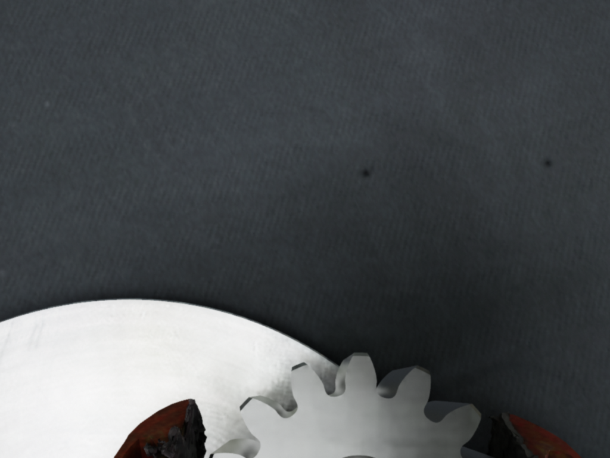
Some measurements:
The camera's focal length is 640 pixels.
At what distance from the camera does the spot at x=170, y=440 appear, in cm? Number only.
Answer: 8.2
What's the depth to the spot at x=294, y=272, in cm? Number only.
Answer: 13.1
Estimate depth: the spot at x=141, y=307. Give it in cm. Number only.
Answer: 12.1
